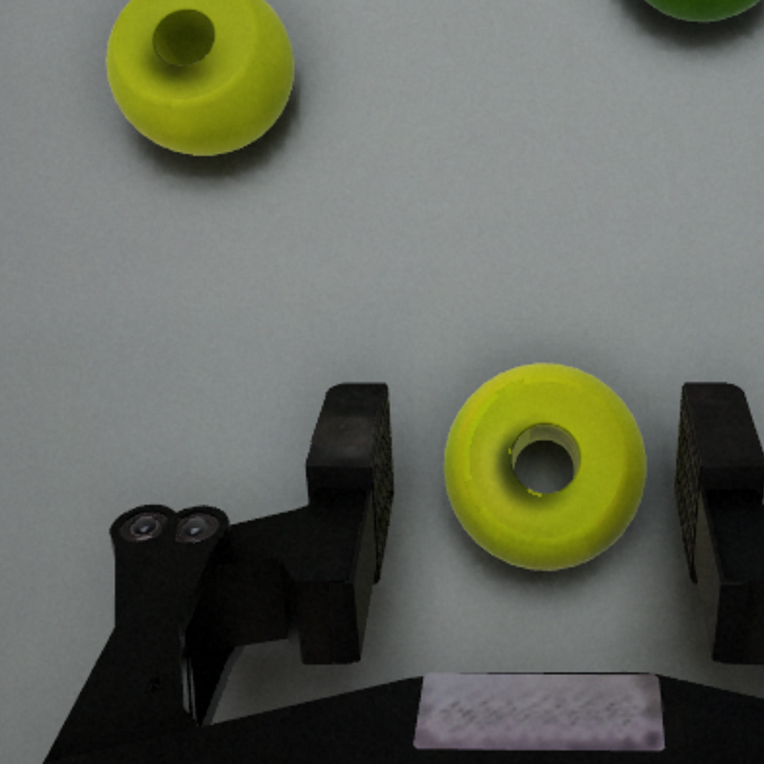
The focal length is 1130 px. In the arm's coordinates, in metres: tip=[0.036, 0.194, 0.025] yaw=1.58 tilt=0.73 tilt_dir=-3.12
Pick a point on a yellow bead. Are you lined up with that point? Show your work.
Yellow bead: at (199, 65)
Where the gripper would land if lowered straight down: (533, 465)
Gap right in the image ≈ -0.048 m
Gap up in the image ≈ 0.056 m
Image right, in the arm's axes = (cos(yaw), sin(yaw)) = (cos(1.58), sin(1.58)) = (-0.009, 1.000)
Image up, in the arm's axes = (-sin(yaw), cos(yaw)) = (-1.000, -0.009)
Move = gap right × image right + gap up × image up = -0.048 × (-0.009, 1.000) + 0.056 × (-1.000, -0.009) = (-0.056, -0.049) m
Target = tip + move = (0.036, 0.194) + (-0.056, -0.049) = (-0.020, 0.145) m
Length of the move = √((-0.056)² + (-0.049)²) = 0.074 m
Lined up (within 0.02 m)? 0.074 ≥ 0.02, so no
